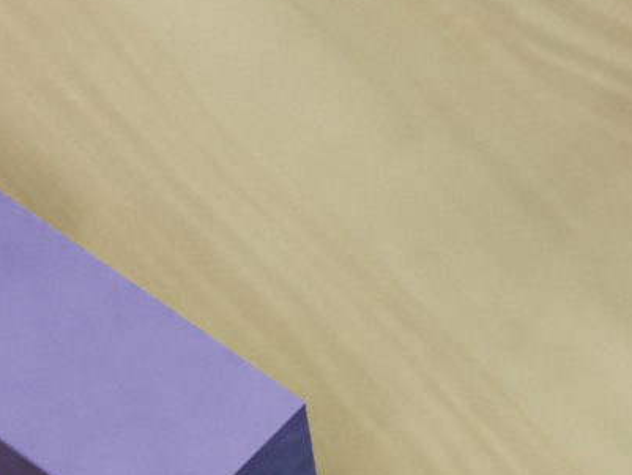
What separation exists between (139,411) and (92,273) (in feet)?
0.096

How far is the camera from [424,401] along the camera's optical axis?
829 mm

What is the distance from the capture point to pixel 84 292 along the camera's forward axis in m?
0.713

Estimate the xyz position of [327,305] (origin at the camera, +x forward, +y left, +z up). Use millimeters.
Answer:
(844, -2, -13)

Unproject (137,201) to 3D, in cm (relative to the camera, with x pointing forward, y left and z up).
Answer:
(86.3, 3.6, 0.7)

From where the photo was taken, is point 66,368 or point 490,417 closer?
point 66,368

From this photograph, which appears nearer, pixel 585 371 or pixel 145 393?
pixel 145 393

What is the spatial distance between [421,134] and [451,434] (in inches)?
2.86

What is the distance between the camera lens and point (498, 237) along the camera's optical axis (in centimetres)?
85.0

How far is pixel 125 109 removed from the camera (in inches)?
34.53

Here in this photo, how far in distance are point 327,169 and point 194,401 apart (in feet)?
0.562

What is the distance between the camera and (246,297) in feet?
2.779

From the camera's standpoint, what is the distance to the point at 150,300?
0.711 m

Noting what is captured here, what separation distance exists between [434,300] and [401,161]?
35 millimetres

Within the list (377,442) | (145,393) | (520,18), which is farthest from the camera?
(520,18)

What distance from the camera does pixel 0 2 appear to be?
897 millimetres

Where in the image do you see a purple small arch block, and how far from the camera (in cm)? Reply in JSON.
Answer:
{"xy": [96, 407], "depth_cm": 70.0}

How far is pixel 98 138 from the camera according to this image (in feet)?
2.866
